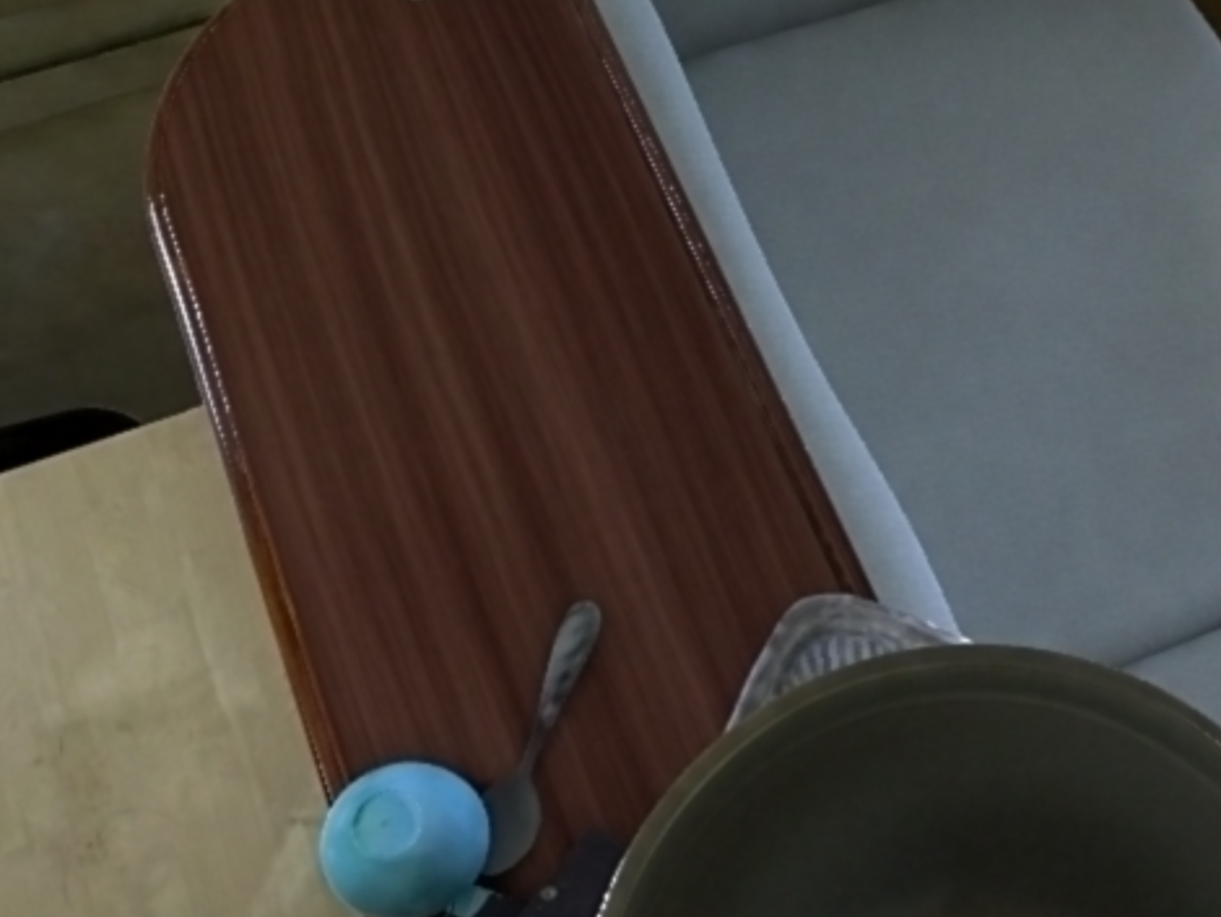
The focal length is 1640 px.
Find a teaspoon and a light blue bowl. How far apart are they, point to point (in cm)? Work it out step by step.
Teaspoon: pixel (575, 642), depth ≈ 79.2 cm
Light blue bowl: pixel (388, 824), depth ≈ 72.0 cm
Difference in the image plane ≈ 10.2 cm
Depth difference = 79.2 − 72.0 = 7.2 cm
Distance = √(difference in the image plane² + depth difference²) = √(10.2² + 7.2²) = 12.5 cm
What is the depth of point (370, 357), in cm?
85.1
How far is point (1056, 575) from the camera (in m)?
1.499
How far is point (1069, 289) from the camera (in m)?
1.621
